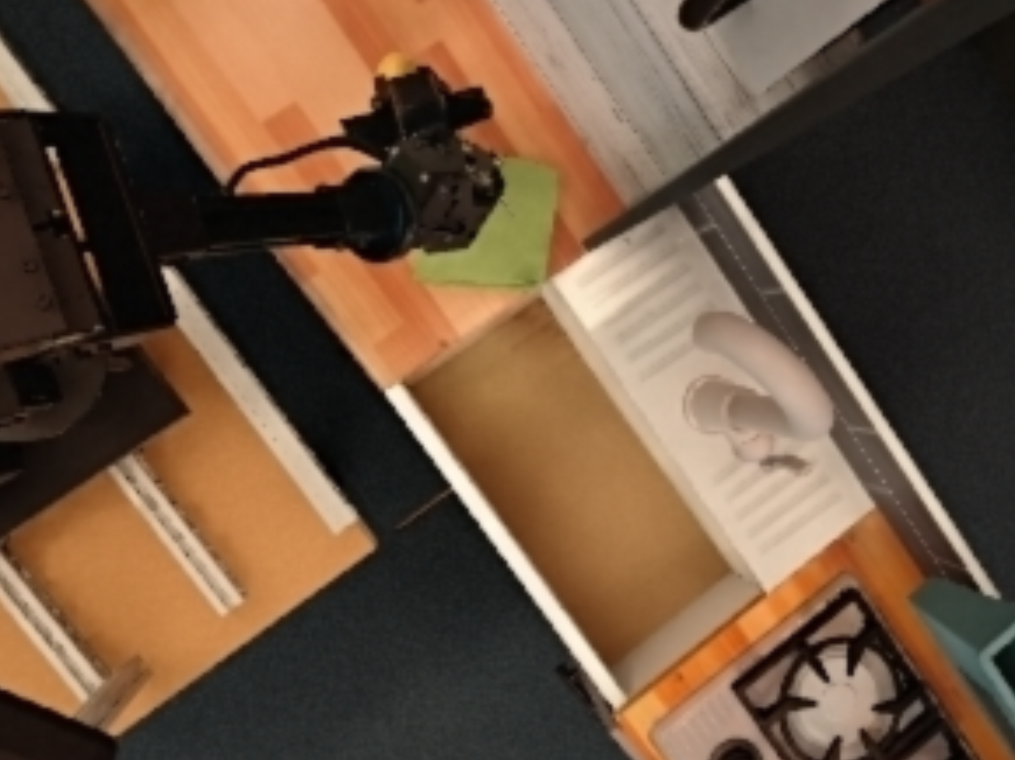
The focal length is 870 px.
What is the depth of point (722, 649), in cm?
75.3
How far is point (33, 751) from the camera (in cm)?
28.8
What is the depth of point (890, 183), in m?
1.391
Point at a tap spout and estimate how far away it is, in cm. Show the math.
Pixel: (799, 397)
Edges: (696, 322), (815, 441)
Apparent size = √((815 - 696)² + (441 - 322)²) = 168 px
Actual size ≈ 10.5 cm
Distance from the camera = focal length × actual size / apparent size = 870 × 10.5 / 168 = 54.4 cm
